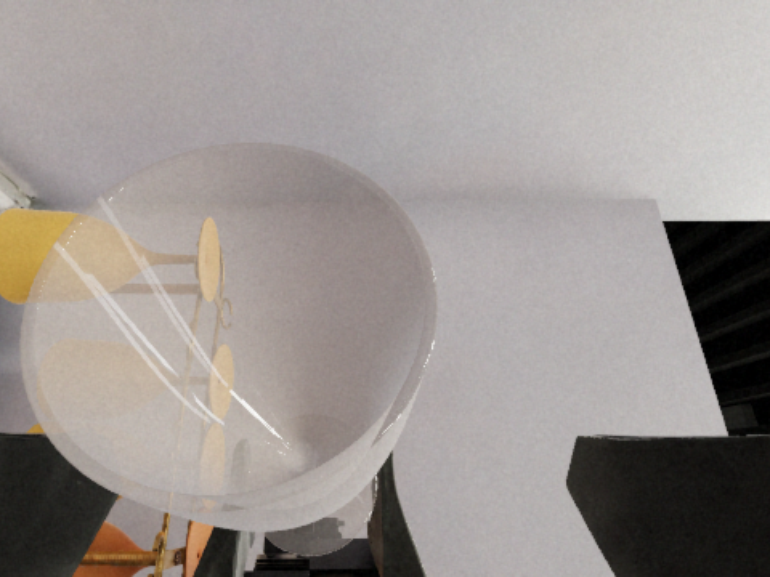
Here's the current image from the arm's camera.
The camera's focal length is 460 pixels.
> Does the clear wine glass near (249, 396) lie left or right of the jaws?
The clear wine glass near (249, 396)? left.
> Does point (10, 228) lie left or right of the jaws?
Point (10, 228)? left.
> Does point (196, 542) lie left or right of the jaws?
Point (196, 542)? left.
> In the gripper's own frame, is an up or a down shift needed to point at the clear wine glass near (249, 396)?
The gripper should go down.
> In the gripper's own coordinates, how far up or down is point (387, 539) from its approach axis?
The gripper should go 15.6 cm down.
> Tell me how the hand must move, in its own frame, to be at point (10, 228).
You'd move 26.8 cm left, 5.1 cm down and 29.6 cm forward.
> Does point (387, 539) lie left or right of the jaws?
Point (387, 539)? right.
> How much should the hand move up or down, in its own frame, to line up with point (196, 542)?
Should be 30.3 cm down.
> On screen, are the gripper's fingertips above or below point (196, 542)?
In the photo, the gripper's fingertips are above point (196, 542).
